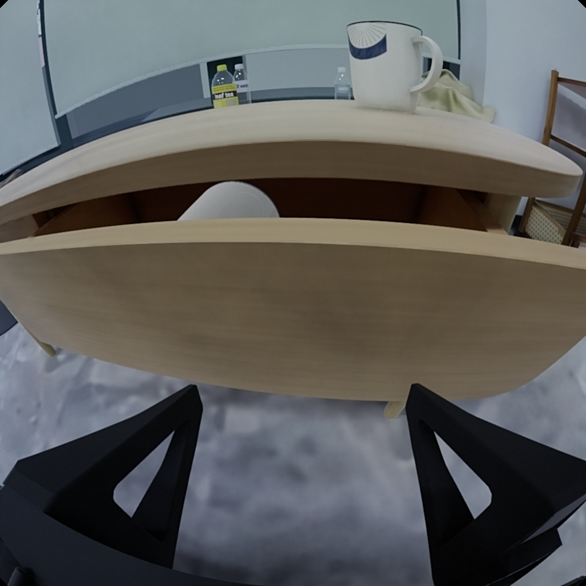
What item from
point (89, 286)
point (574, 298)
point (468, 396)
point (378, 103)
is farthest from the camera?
point (378, 103)

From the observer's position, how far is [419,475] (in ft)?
0.267

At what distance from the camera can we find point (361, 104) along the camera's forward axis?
24.2 centimetres

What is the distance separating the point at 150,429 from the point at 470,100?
3.569 ft

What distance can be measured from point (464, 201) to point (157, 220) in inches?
12.58

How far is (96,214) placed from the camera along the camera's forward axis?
0.777ft

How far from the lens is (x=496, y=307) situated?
0.082 metres

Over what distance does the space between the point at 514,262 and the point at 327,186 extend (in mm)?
211

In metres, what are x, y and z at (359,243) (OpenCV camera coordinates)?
(0.018, -0.013, 0.073)

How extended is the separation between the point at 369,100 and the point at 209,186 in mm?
188

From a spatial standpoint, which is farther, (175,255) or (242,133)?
(242,133)

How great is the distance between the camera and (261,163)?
4.07 inches

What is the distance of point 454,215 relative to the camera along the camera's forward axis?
0.165 meters

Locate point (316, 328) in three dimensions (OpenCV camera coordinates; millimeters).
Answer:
(9, 13, 105)

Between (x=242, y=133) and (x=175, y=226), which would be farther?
(x=242, y=133)

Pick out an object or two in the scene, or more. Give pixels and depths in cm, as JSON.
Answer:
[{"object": "small clear water bottle", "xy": [339, 82], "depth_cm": 79.2}, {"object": "leaf tea bottle", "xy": [224, 88], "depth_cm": 73.4}, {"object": "white mug", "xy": [371, 50], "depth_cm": 18.9}]

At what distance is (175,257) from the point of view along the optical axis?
3.37 inches

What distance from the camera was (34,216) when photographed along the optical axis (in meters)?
0.187
